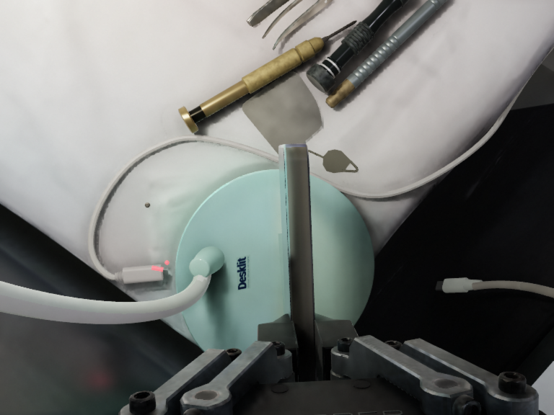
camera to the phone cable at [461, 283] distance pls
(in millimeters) About 341 millimeters.
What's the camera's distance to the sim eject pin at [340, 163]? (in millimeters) About 335 millimeters.
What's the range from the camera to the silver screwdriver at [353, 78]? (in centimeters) About 32.3 centimeters.
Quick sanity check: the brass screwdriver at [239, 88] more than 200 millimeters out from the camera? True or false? True.
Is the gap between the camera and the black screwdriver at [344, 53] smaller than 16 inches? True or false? True.
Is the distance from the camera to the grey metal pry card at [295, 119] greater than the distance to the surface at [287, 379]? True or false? True.
